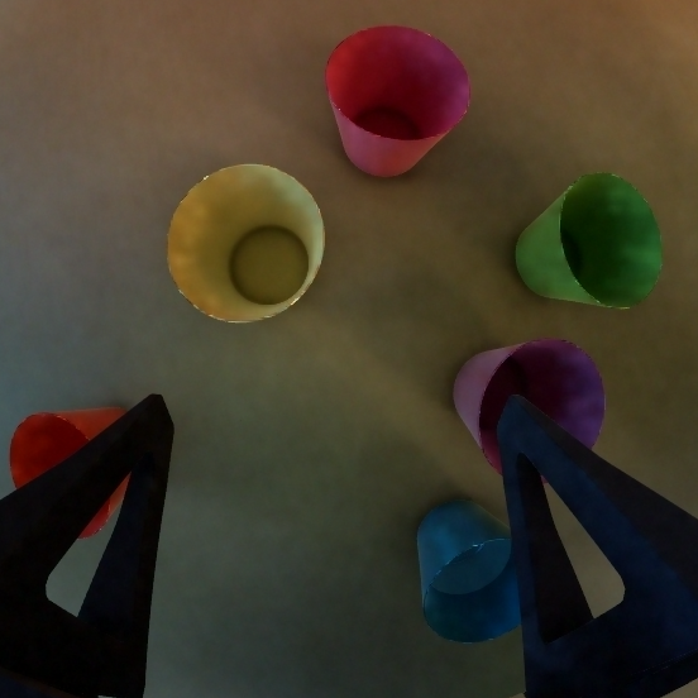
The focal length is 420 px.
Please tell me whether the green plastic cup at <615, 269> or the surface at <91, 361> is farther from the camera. The surface at <91, 361>.
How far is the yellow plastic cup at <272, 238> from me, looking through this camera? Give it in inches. 10.2 inches.
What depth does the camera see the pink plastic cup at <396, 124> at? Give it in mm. 258 millimetres.
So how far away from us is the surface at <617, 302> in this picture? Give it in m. 0.201 metres.
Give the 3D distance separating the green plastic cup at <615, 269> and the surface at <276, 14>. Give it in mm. 314 millimetres.
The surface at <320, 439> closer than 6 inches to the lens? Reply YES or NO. NO.
